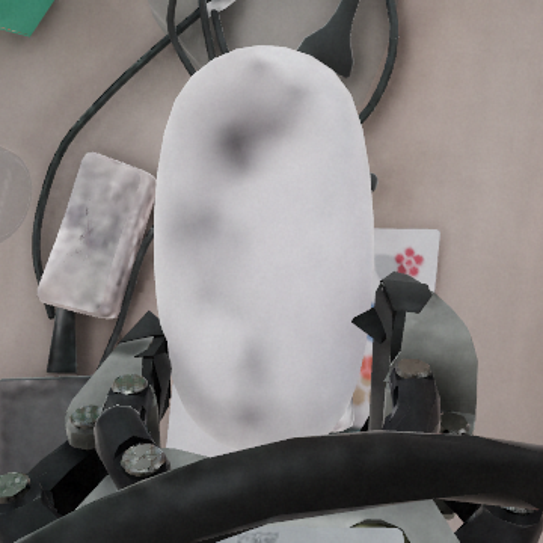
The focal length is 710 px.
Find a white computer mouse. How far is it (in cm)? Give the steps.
Position in the image: (255, 239)
Endpoints: (154, 248), (374, 248)
Span in the image = 374 - 154 = 220 px
True span ≈ 5.8 cm
Distance from the camera = focal length × true span / span in the image = 710 × 5.8 / 220 = 18.7 cm
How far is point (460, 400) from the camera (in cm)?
16.2
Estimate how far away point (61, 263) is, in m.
0.410
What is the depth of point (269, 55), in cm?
18.1
